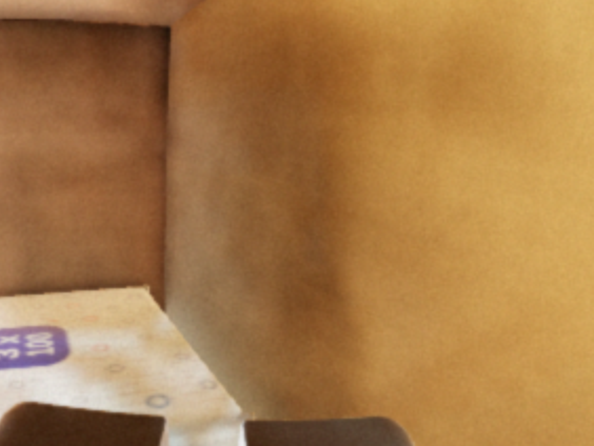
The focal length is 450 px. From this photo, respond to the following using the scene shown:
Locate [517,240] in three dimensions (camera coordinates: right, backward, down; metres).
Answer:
(0.042, -0.078, 0.003)

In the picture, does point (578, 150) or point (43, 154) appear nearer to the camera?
point (578, 150)

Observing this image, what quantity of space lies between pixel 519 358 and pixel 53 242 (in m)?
0.246

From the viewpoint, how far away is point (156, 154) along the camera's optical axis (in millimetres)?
261

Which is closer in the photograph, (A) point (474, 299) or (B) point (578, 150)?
(B) point (578, 150)

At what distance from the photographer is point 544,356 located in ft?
0.238

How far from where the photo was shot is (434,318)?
0.316 ft

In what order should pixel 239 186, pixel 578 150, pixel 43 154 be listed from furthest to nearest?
pixel 43 154 → pixel 239 186 → pixel 578 150

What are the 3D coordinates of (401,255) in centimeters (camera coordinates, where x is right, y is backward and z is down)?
(2.5, -10.5, 0.8)

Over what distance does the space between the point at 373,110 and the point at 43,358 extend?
0.160 m

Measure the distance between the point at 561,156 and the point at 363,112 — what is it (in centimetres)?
5.6

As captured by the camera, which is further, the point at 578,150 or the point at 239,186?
the point at 239,186

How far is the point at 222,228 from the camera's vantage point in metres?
0.195

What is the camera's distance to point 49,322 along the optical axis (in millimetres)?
194

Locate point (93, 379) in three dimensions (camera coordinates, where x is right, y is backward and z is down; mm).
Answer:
(-77, -151, 62)

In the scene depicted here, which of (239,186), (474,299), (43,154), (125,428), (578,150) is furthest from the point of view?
(43,154)

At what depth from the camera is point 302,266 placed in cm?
14.2

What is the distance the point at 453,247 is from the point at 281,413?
0.100 m

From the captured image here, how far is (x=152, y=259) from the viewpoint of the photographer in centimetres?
27.2

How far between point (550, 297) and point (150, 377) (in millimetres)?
144

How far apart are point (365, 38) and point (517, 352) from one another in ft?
0.272

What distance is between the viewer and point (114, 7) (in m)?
0.203

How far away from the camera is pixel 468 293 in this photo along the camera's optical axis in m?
0.088
